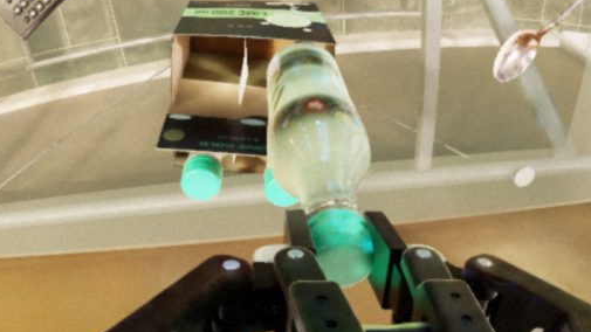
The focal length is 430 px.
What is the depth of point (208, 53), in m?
0.384
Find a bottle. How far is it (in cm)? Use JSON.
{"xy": [309, 161], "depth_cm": 17.8}
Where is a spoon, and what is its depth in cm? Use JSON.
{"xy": [508, 63], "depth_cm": 37.1}
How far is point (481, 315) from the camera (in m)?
0.083
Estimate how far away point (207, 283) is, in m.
0.106
